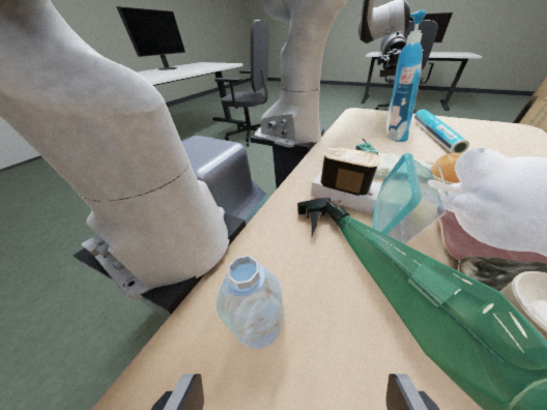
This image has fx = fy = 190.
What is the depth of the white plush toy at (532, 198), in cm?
22.1
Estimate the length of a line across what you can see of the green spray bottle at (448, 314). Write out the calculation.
Physical span ≈ 8.6 cm
Endpoints: (418, 345), (482, 282)
Span in the image = √((482 - 418)² + (345 - 282)²) = 90 px
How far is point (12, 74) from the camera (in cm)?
12.3
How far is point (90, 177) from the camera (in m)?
0.167
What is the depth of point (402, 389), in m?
0.079
